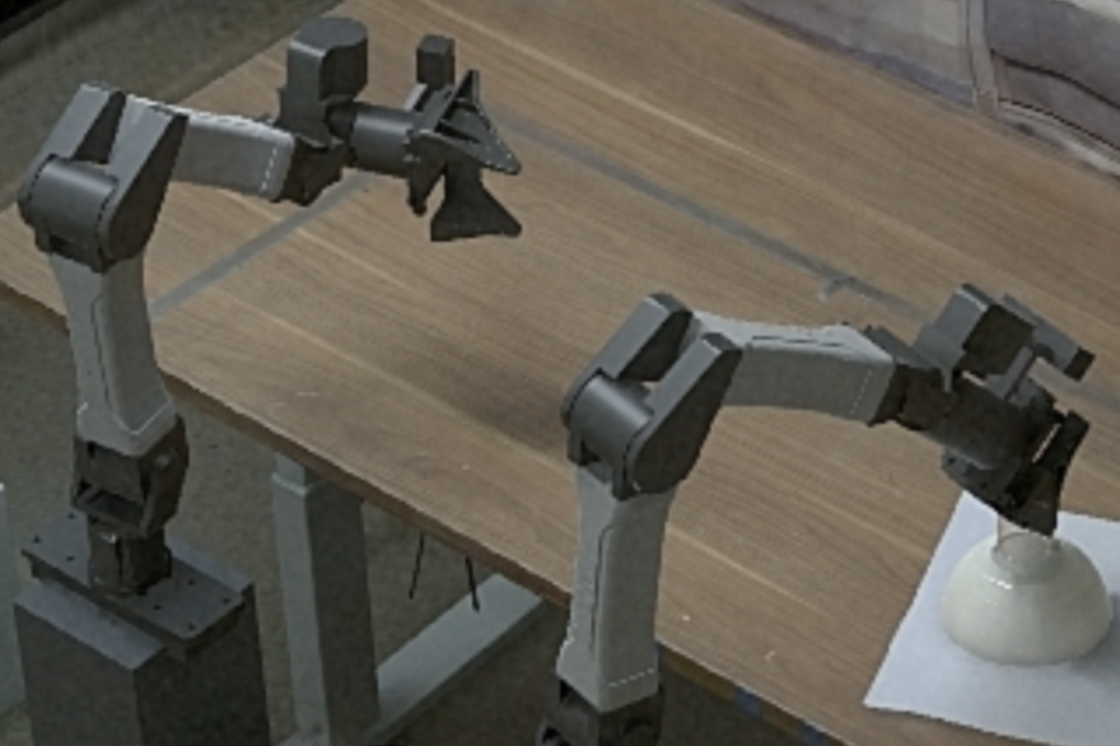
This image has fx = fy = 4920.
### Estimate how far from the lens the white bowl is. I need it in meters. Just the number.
3.97

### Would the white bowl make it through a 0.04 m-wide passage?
no

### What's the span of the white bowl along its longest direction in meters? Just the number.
0.14

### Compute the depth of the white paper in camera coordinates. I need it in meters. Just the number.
3.92

